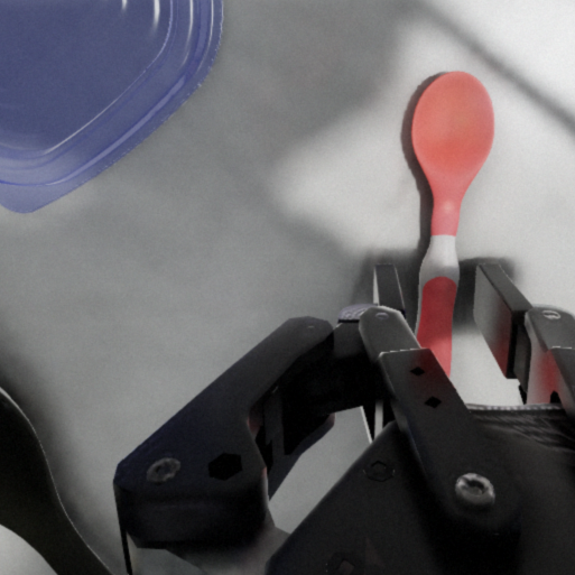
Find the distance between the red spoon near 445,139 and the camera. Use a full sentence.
The range from the camera to the red spoon near 445,139 is 0.138 m.
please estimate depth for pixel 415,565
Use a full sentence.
Pixel 415,565 has a depth from the camera of 0.066 m.
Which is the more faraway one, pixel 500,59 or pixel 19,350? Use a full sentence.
For pixel 500,59 versus pixel 19,350, the deeper object is pixel 19,350.
